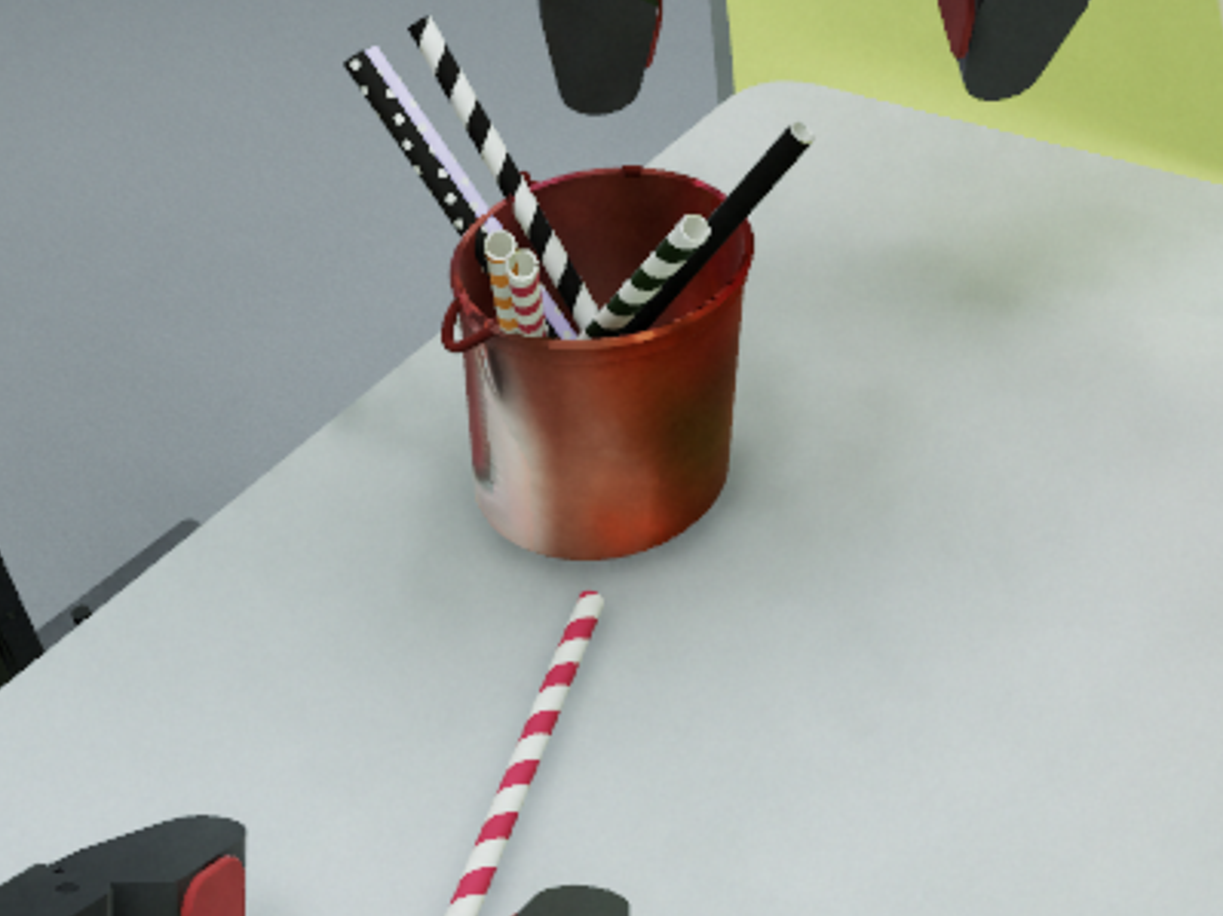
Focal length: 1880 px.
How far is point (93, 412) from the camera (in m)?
2.00
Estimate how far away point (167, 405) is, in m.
2.00
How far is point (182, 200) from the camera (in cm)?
229.5
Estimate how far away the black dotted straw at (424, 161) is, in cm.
63.6
